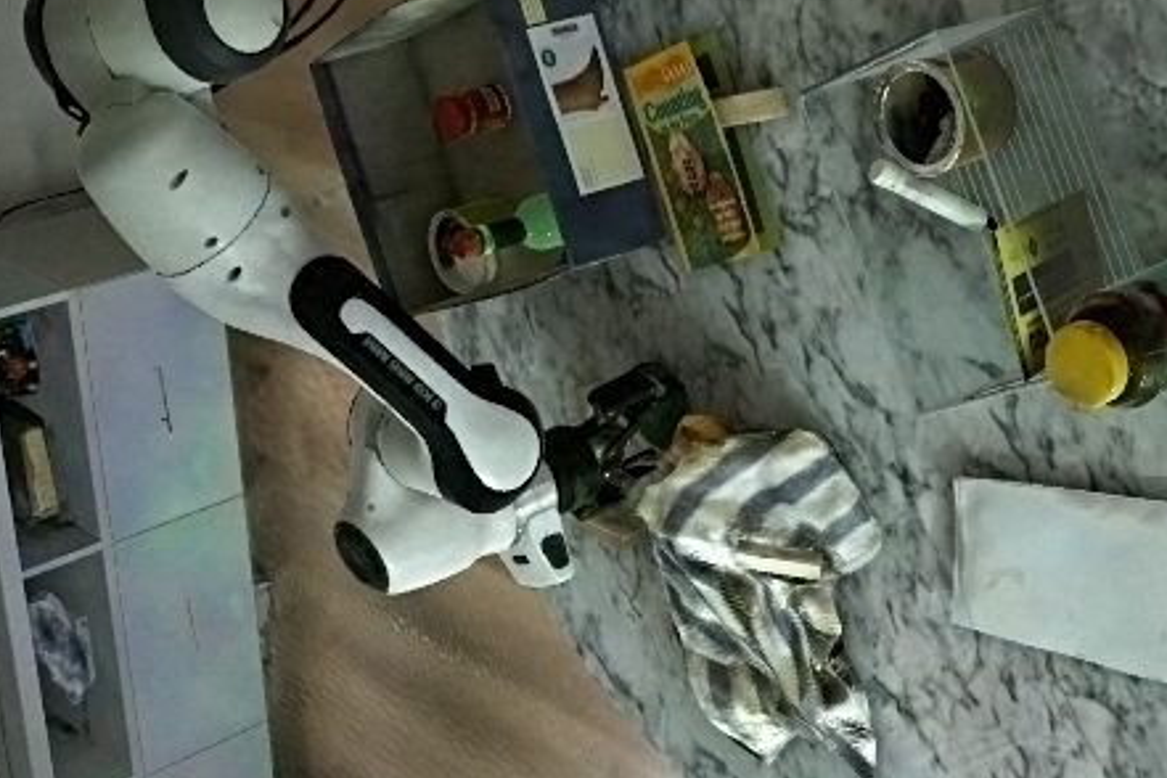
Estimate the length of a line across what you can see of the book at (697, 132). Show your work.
Actual size ≈ 19.0 cm
Edge pixels: (670, 47), (737, 259)
Apparent size = √((737 − 670)² + (259 − 47)²) = 222 px
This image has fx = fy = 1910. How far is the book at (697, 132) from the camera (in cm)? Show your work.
Distance from the camera = focal length × actual size ÷ apparent size = 1910 × 19.0 ÷ 222 = 163.5 cm
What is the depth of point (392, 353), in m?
1.427
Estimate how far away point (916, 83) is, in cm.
145.4
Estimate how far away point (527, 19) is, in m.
1.667
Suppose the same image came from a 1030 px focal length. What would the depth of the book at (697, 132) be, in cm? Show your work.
Distance from the camera = focal length × actual size ÷ apparent size = 1030 × 19.0 ÷ 222 = 88.2 cm
